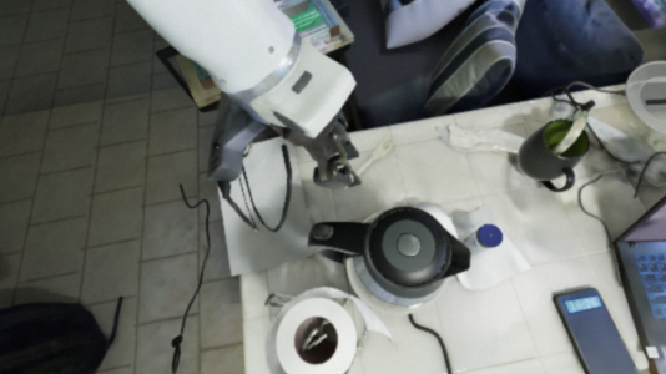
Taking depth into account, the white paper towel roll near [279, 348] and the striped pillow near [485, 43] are 103 centimetres apart.
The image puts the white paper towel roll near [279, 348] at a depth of 29 centimetres.
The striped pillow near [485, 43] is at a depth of 94 centimetres.
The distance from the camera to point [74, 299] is 155 centimetres.
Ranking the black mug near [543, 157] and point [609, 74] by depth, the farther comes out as point [609, 74].
